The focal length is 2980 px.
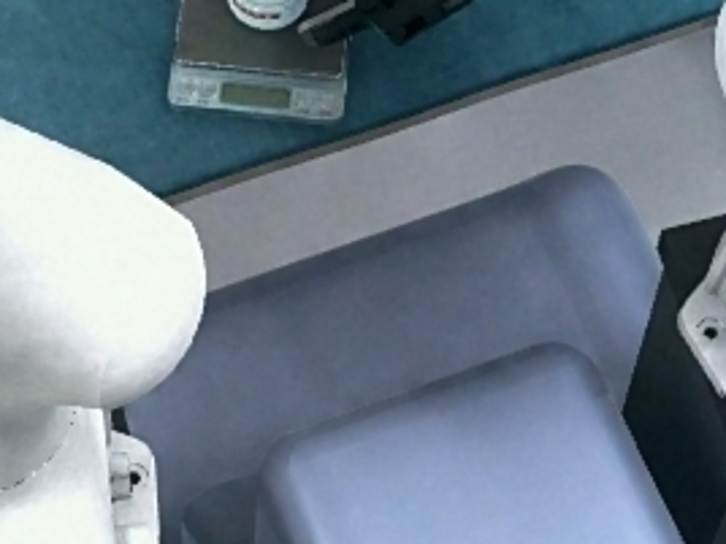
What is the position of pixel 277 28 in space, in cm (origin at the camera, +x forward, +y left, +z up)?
(178.8, 5.1, 14.6)

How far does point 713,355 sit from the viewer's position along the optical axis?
169.4 centimetres

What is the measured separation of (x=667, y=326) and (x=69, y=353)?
623 millimetres

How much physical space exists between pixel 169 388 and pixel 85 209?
0.80m

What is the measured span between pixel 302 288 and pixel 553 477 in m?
0.51

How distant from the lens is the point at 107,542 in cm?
155.6

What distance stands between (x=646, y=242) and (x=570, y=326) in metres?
0.09

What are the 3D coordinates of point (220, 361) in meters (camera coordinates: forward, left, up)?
(2.098, 0.100, -0.063)

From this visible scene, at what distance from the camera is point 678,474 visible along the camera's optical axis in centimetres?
189.1

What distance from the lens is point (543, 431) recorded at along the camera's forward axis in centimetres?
166.3

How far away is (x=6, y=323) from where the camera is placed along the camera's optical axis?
4.237 feet

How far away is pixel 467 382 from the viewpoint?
1.68m

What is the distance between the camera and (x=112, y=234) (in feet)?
4.24

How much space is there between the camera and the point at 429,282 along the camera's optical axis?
2133 millimetres

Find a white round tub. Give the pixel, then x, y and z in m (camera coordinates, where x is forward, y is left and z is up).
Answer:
[261, 4], at (1.758, 0.060, 0.158)
